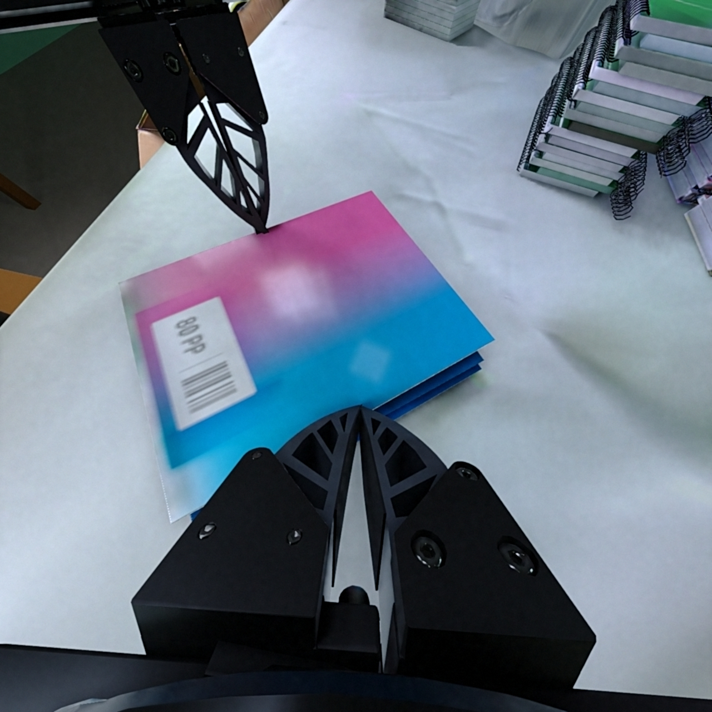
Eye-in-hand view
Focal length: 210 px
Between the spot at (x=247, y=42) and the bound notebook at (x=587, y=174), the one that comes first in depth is the bound notebook at (x=587, y=174).
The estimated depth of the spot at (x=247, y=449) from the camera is 11.0 cm.
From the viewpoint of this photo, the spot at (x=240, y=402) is 11.8 cm away.
